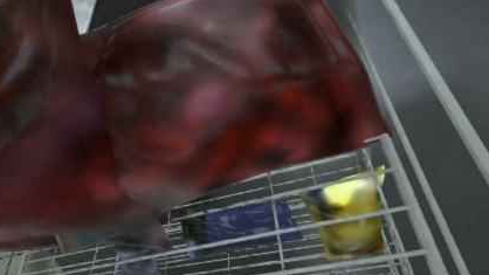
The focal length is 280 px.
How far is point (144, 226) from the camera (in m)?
0.185
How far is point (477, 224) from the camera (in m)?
0.642
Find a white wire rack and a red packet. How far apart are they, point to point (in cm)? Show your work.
White wire rack: at (425, 245), depth ≈ 14.1 cm
Red packet: at (171, 101), depth ≈ 16.0 cm
Gap across the image ≈ 15.1 cm
Depth gap = 16.0 - 14.1 = 1.9 cm
Straight-line distance = √(gap across the image² + depth gap²) = √(15.1² + 1.9²) = 15.2 cm
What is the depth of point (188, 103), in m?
0.162
